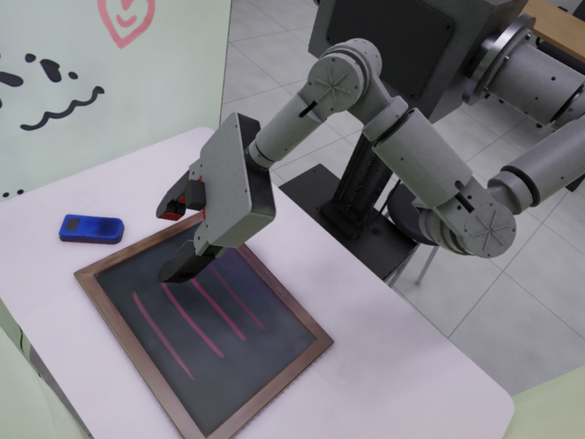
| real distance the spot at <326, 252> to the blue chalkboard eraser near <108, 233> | 0.46 meters. |
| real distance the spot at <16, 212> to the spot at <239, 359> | 0.54 meters. |
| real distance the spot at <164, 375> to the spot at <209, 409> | 0.09 meters. |
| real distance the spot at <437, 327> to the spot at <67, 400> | 1.44 meters. |
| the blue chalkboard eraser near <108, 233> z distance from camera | 0.78 meters. |
